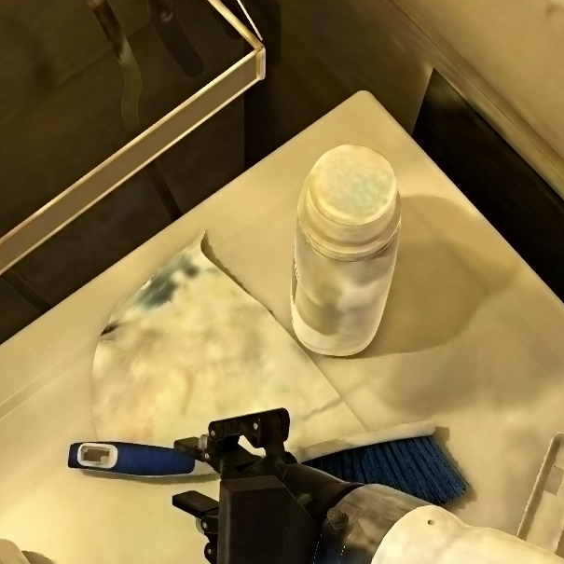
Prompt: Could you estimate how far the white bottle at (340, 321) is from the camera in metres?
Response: 0.817m

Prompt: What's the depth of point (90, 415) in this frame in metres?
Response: 0.900m

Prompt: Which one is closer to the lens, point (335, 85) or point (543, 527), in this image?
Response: point (543, 527)

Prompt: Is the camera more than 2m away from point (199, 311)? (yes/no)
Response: no

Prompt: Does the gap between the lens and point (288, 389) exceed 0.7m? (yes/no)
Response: yes

